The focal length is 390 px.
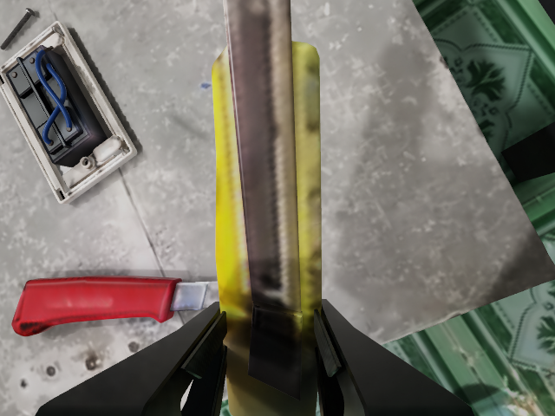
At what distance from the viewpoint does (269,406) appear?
0.150m

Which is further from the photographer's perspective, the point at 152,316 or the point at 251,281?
the point at 152,316

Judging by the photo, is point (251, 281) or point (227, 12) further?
point (251, 281)

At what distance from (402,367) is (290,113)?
0.232ft

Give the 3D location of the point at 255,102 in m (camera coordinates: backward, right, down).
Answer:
(-0.108, -0.006, -0.029)

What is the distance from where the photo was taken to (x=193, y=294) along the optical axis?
257 millimetres

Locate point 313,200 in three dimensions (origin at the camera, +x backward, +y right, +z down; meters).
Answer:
(-0.119, 0.011, -0.002)

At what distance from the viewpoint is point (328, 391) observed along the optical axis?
0.419ft

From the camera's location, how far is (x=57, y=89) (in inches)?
10.83

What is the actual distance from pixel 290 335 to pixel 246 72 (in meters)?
0.086

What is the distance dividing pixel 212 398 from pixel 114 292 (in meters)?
0.163

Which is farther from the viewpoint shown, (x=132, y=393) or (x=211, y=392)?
(x=211, y=392)

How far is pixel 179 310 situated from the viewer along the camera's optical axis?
25.9 cm

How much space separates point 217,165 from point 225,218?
17 millimetres

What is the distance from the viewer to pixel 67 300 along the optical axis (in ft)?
0.896

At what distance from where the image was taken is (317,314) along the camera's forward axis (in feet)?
0.418

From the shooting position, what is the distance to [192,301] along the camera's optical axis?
25.7 centimetres
